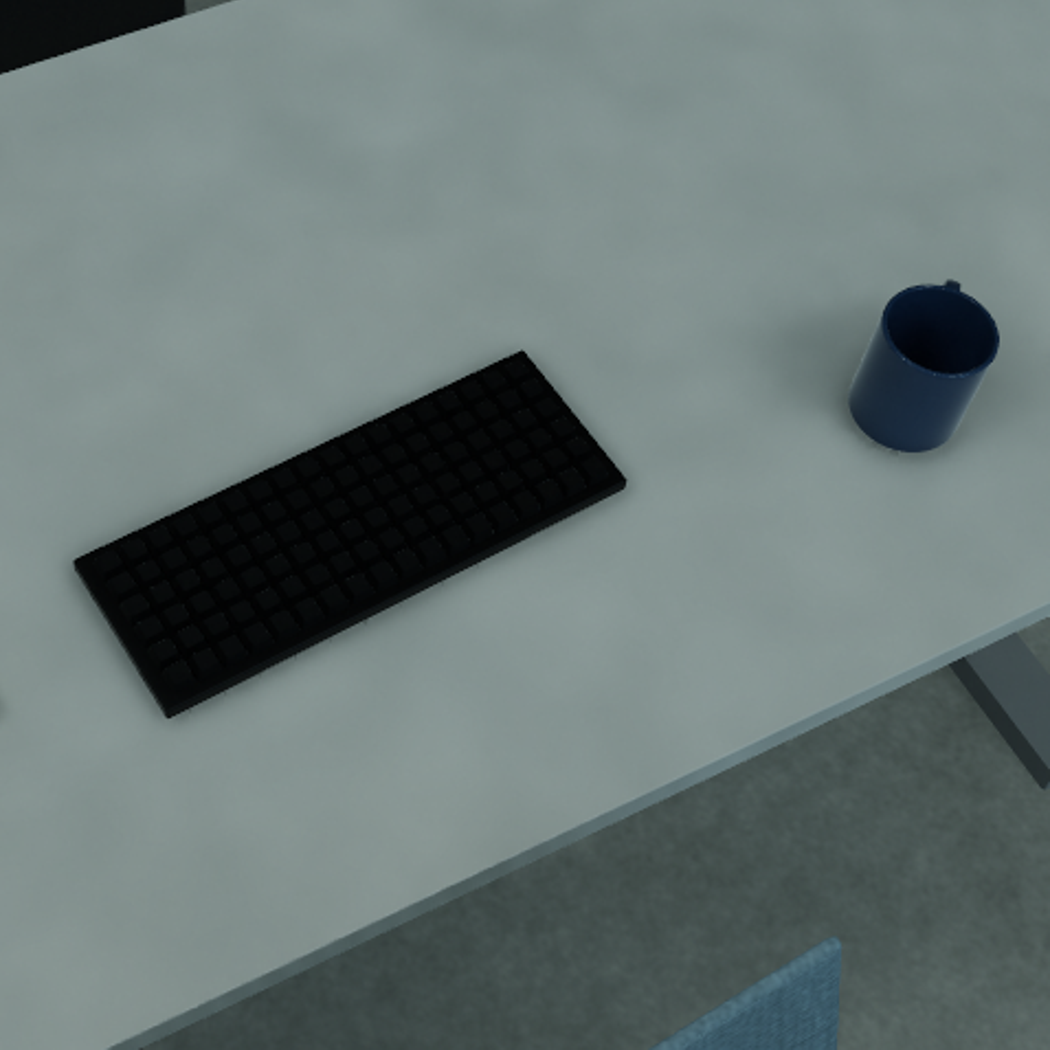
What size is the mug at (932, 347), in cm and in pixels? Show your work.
Real size ≈ 11.7 cm
Edges: (883, 445), (960, 292)
Size in the image = sqrt((960 - 883)^2 + (445 - 292)^2) = 171 px
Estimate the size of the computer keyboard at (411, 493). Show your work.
Real size ≈ 35.4 cm
Edges: (118, 640), (573, 413)
Size in the image = sqrt((573 - 118)^2 + (640 - 413)^2) = 508 px
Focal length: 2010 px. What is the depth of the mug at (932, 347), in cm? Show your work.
Distance = focal length * real size / size in the image = 2010 * 11.7 / 171 = 137.5 cm
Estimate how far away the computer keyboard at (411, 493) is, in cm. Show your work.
Distance = focal length * real size / size in the image = 2010 * 35.4 / 508 = 140.1 cm
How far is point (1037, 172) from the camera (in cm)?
157.7
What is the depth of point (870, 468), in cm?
141.4
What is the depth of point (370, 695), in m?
1.297
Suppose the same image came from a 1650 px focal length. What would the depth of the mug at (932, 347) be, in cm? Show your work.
Distance = focal length * real size / size in the image = 1650 * 11.7 / 171 = 112.9 cm
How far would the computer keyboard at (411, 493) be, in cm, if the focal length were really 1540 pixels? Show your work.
Distance = focal length * real size / size in the image = 1540 * 35.4 / 508 = 107.3 cm
